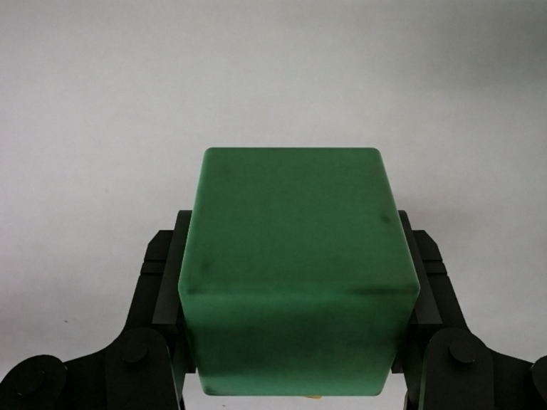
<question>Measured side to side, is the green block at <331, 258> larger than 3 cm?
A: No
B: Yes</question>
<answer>B: Yes</answer>
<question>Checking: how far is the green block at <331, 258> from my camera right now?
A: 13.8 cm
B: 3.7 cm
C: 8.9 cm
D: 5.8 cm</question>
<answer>C: 8.9 cm</answer>
